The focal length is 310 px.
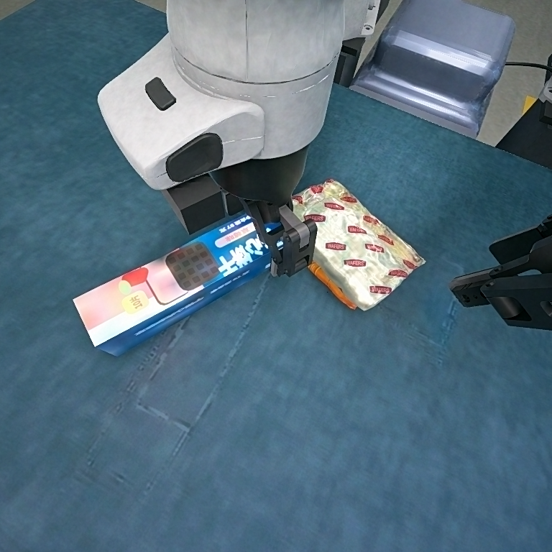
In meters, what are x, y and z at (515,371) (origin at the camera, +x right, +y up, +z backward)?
(0.261, -0.104, -0.336)

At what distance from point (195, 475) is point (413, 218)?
0.387 m

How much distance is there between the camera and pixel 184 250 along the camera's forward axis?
1.041ft

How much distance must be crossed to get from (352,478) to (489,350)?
0.205 metres

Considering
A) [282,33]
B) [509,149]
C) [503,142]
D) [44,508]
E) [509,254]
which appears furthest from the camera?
[503,142]

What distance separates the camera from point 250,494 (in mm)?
274

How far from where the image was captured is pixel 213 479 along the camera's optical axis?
10.90 inches

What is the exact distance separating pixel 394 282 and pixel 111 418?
1.006 ft

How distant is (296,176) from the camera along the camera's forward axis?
0.221 metres

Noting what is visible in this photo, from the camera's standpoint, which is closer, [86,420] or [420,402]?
[86,420]

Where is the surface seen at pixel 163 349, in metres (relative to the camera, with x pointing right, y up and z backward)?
(-0.117, -0.077, -0.321)

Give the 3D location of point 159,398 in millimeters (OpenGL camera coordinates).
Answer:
(-114, -120, -301)

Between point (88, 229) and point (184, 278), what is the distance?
6.47 inches

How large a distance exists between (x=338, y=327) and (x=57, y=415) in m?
0.290

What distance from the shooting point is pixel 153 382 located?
0.307 metres

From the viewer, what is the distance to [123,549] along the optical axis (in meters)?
0.253

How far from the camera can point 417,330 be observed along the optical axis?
1.140ft

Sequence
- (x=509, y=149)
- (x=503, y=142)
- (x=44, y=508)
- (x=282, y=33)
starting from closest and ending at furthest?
(x=282, y=33), (x=44, y=508), (x=509, y=149), (x=503, y=142)

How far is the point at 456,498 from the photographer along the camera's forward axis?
283 millimetres

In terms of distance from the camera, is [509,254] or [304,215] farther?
[304,215]

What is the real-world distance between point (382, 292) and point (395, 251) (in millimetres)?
59

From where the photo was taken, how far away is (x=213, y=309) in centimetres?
34.3
